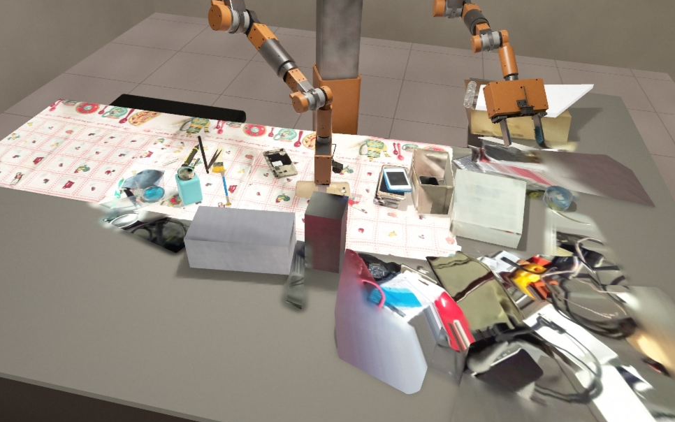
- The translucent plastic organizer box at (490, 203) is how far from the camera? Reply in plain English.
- I'd say 1.31 m.
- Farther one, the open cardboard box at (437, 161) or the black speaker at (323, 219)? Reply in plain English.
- The open cardboard box lies farther out.
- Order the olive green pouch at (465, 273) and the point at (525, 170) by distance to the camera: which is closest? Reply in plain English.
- Closer: the olive green pouch at (465, 273)
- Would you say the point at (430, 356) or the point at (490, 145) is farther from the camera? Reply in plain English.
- The point at (490, 145) is more distant.
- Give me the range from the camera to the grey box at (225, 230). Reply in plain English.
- It's roughly 1.14 m from the lens.
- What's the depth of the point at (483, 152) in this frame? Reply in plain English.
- Close to 1.50 m.
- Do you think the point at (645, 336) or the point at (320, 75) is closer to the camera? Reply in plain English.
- The point at (645, 336) is the nearer one.
